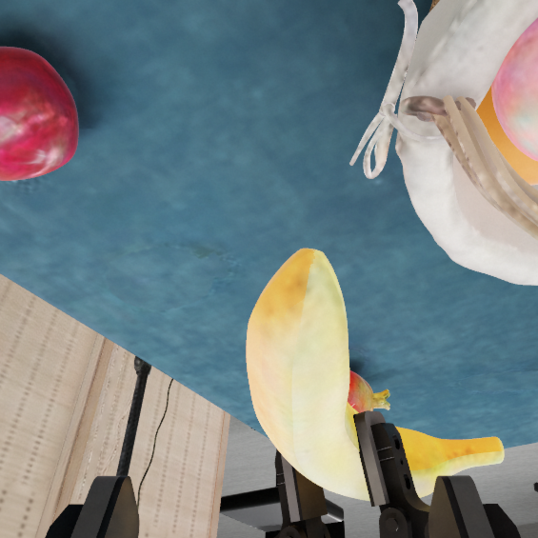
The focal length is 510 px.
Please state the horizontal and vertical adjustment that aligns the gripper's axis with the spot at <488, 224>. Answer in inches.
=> 4.5 inches to the right, 0.7 inches down
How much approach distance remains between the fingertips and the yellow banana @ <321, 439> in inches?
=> approx. 2.3 inches
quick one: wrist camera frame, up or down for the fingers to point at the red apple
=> up
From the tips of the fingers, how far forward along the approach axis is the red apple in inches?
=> approx. 7.9 inches
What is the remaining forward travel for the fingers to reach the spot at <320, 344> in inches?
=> approx. 1.6 inches
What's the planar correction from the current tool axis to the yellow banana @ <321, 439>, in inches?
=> 0.5 inches to the right, 1.9 inches down
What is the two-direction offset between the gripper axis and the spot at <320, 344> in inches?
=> 0.4 inches to the right, 0.5 inches up
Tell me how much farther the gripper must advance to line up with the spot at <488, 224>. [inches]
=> approx. 7.2 inches
